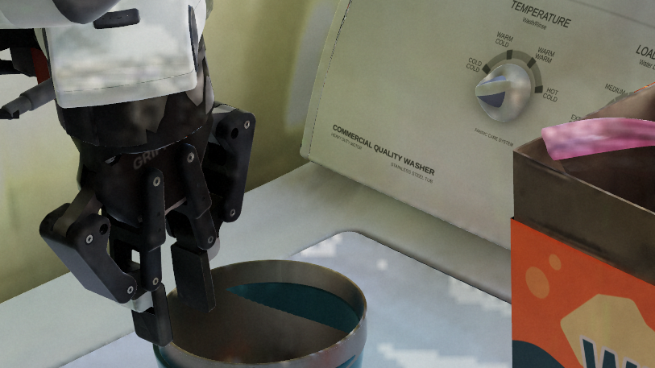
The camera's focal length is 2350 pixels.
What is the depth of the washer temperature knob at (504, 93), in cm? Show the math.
True size: about 3.5 cm
Endpoints: (485, 110), (527, 74)
Size in the image = sqrt((527 - 485)^2 + (110 - 74)^2) = 55 px
Distance = focal length * true size / size in the image = 2350 * 3.5 / 55 = 149.5 cm
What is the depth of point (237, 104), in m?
1.60
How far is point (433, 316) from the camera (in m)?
1.40
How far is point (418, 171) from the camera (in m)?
1.49
